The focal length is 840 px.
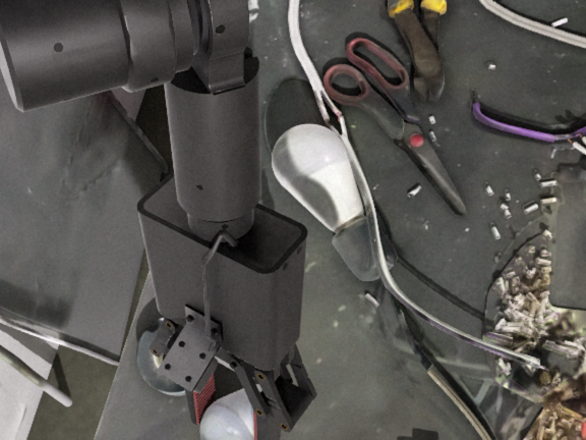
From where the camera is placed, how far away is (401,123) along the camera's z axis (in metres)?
0.737

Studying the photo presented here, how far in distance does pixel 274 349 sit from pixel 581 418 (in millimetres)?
280

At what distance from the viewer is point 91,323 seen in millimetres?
1388

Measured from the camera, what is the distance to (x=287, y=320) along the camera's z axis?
49.6 cm

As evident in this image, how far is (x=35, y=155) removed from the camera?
118.3 cm

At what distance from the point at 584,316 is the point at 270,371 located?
289 mm

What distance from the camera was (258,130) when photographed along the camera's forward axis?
42.3 centimetres

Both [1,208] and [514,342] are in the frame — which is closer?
[514,342]

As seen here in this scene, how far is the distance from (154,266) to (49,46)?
205mm

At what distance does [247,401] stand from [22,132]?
2.198 feet

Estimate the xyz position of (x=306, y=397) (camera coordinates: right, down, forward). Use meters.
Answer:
(0.009, 0.119, 0.560)

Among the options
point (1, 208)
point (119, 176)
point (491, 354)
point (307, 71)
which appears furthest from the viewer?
point (119, 176)

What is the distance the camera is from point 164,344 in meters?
0.579

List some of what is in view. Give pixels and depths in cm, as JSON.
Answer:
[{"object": "scissors", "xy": [405, 135], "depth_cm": 73.7}, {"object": "long white strip", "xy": [522, 21], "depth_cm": 76.4}, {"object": "purple tube", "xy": [544, 135], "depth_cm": 72.5}, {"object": "light bulb", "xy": [332, 187], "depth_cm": 67.9}]

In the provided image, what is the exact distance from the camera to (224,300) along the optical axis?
0.486 m

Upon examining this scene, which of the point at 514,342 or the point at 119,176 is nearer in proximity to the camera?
the point at 514,342

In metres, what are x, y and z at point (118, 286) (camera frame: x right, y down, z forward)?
(-0.309, 0.118, 1.480)

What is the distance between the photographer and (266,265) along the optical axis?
450 mm
